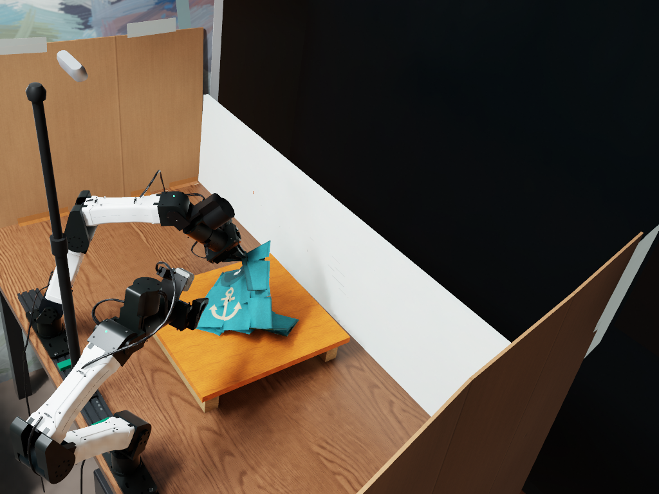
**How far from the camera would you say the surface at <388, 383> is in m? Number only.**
1.96

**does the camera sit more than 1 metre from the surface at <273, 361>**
Yes.

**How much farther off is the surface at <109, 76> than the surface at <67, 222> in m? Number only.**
0.61

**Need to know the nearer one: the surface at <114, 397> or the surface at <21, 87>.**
surface at <114, 397>

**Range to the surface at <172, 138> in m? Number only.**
2.50

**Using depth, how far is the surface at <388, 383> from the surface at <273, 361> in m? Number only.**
0.35

